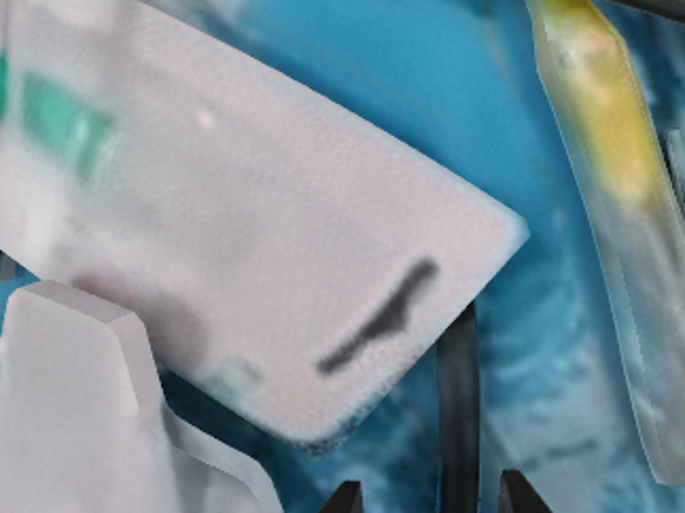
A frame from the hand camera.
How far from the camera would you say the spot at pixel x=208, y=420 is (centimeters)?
13
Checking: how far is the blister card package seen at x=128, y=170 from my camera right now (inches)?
4
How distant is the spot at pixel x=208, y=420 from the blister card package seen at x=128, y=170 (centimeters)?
5
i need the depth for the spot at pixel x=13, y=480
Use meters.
0.10
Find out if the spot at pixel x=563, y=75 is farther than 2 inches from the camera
Yes.
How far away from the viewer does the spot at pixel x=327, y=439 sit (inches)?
4
